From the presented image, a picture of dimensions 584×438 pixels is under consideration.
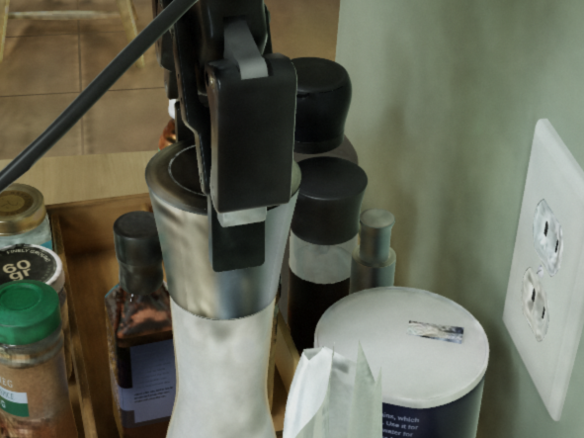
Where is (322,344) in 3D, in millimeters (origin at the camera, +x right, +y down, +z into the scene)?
(15, 60, 551)

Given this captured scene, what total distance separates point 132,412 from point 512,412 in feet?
0.712

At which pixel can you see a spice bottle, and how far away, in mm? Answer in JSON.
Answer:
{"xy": [18, 381], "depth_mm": 616}

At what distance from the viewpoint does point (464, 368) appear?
0.539m

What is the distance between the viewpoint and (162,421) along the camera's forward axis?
0.670 meters

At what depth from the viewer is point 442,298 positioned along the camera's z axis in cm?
58.2

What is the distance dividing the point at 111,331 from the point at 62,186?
0.317m

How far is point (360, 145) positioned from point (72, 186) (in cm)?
23.7

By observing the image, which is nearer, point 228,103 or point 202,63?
point 228,103

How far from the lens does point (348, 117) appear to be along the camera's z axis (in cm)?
93.5

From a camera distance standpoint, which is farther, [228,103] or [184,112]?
[184,112]

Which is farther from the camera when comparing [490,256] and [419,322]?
[490,256]

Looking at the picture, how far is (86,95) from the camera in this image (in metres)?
0.281

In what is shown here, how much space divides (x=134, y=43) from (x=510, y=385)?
36.0 cm

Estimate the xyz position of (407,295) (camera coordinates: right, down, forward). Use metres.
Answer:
(0.059, 0.039, 0.584)

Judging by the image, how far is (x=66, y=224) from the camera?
0.823 metres

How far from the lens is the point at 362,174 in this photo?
691mm

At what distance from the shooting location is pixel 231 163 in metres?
0.392
